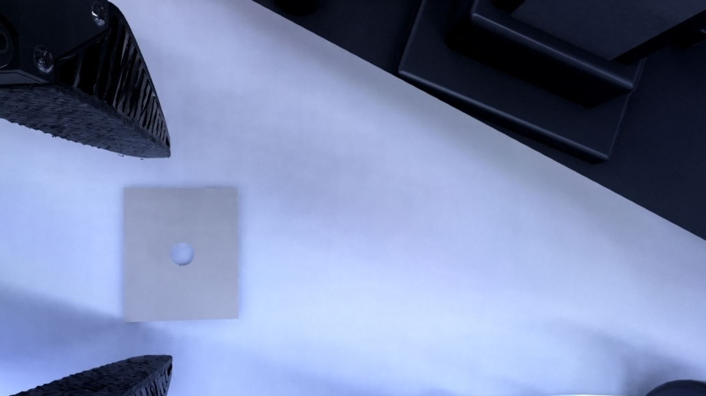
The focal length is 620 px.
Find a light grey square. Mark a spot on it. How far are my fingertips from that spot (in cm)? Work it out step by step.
Where the fingertips would meet: at (165, 256), depth ≈ 19.7 cm
Light grey square: at (147, 249), depth ≈ 21.2 cm
Ahead = object depth - fingertip depth = 21.2 - 19.7 = 1.5 cm
Right of the fingertips ≈ -1.2 cm
Down from the fingertips ≈ -0.2 cm
Straight-line distance = sqrt(ahead^2 + right^2 + down^2) = sqrt(1.5^2 + (-1.2)^2 + (-0.2)^2) = 1.9 cm
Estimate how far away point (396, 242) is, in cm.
23.3
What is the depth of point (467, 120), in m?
0.252
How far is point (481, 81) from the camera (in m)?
0.633
